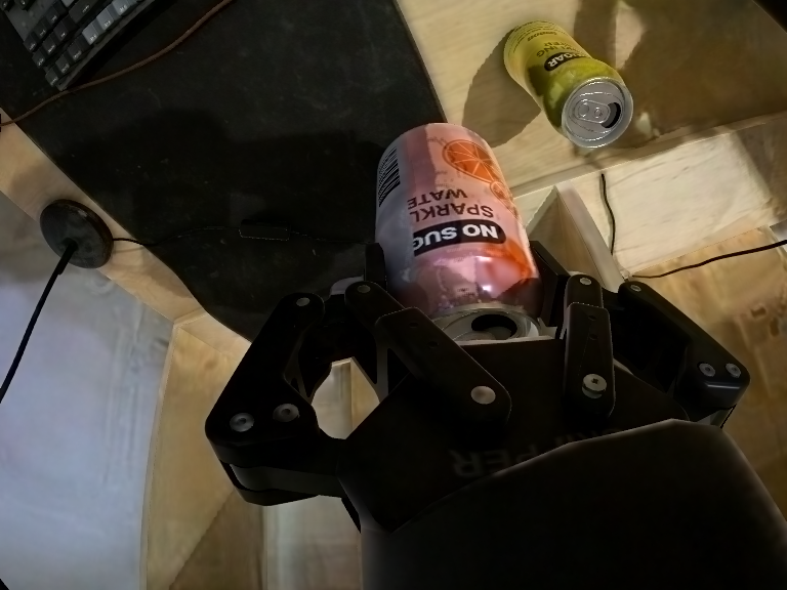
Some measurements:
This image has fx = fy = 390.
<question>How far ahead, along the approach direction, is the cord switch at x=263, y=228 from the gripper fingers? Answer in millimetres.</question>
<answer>About 243mm.</answer>
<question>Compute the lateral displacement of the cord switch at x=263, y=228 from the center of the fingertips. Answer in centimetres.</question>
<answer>From here, 15.8cm to the left.</answer>
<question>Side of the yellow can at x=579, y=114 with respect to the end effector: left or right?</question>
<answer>I'd say right.</answer>
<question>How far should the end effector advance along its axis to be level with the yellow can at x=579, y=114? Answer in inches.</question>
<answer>The yellow can at x=579, y=114 is 3.1in ahead.</answer>
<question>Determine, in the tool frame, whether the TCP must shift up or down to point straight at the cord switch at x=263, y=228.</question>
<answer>Move down.</answer>
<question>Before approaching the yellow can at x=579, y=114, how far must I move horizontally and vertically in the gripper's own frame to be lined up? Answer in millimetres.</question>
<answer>Go 96mm to the right and 64mm up.</answer>
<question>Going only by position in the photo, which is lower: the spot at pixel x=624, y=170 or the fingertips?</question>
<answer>In the photo, the fingertips appear lower than the spot at pixel x=624, y=170.</answer>
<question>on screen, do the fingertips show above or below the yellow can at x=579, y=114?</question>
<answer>The fingertips appear below the yellow can at x=579, y=114 in the photo.</answer>
